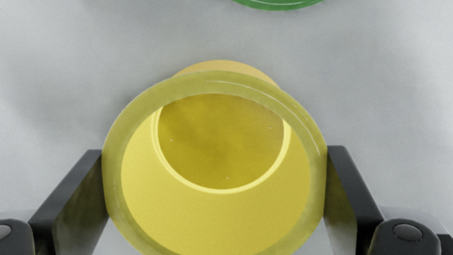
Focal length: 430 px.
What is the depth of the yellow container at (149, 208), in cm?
12.5
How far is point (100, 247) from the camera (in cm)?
17.8
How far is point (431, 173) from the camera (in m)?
0.168
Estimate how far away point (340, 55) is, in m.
0.154
